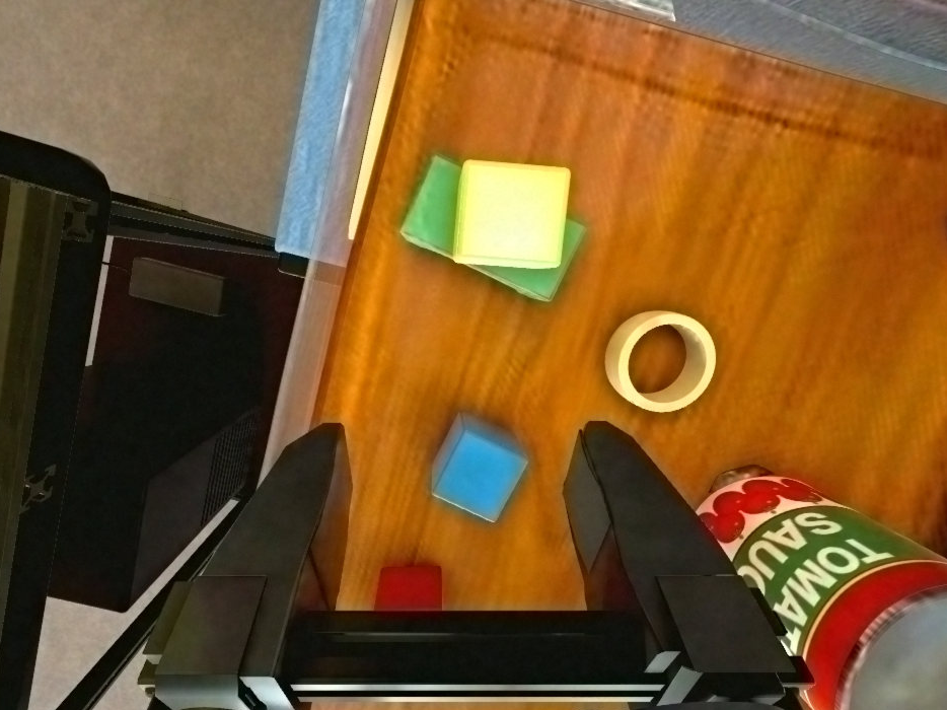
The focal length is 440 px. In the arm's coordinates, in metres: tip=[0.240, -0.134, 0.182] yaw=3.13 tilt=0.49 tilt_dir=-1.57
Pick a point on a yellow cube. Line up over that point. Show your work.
Yellow cube: pixel (501, 206)
Where the gripper would land: (447, 369)
Error right in the image: about 0.013 m
Error up in the image: about 0.060 m
Image right, in the arm's axes = (cos(yaw), sin(yaw)) = (cos(3.13), sin(3.13)) = (-1.000, 0.012)
Image up, in the arm's axes = (-sin(yaw), cos(yaw)) = (-0.012, -1.000)
Move = error right * image right + error up * image up = 0.013 * (-1.000, 0.012) + 0.060 * (-0.012, -1.000) = (-0.014, -0.060) m
New position = tip + move = (0.240, -0.134) + (-0.014, -0.060) = (0.226, -0.194) m
Length of the move = sqrt((-0.014)^2 + (-0.060)^2) = 0.062 m
Lined up to begin with (within 0.02 m)? 0.062 >= 0.02, so no
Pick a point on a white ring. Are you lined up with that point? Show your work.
White ring: pixel (682, 392)
Where the gripper would land: (447, 369)
Error right in the image: about 0.099 m
Error up in the image: about -0.008 m
Image right, in the arm's axes = (cos(yaw), sin(yaw)) = (cos(3.13), sin(3.13)) = (-1.000, 0.012)
Image up, in the arm's axes = (-sin(yaw), cos(yaw)) = (-0.012, -1.000)
Move = error right * image right + error up * image up = 0.099 * (-1.000, 0.012) + (-0.008) * (-0.012, -1.000) = (-0.099, 0.009) m
New position = tip + move = (0.240, -0.134) + (-0.099, 0.009) = (0.141, -0.125) m
Length of the move = sqrt((-0.099)^2 + 0.009^2) = 0.099 m
Lined up (within 0.02 m)? 0.099 >= 0.02, so no
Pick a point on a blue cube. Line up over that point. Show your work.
Blue cube: pixel (483, 468)
Where the gripper would land: (447, 369)
Error right in the image: about 0.013 m
Error up in the image: about -0.034 m
Image right, in the arm's axes = (cos(yaw), sin(yaw)) = (cos(3.13), sin(3.13)) = (-1.000, 0.012)
Image up, in the arm's axes = (-sin(yaw), cos(yaw)) = (-0.012, -1.000)
Move = error right * image right + error up * image up = 0.013 * (-1.000, 0.012) + (-0.034) * (-0.012, -1.000) = (-0.013, 0.034) m
New position = tip + move = (0.240, -0.134) + (-0.013, 0.034) = (0.227, -0.100) m
Length of the move = sqrt((-0.013)^2 + 0.034^2) = 0.036 m
Lined up to begin with (within 0.02 m)? 0.036 >= 0.02, so no
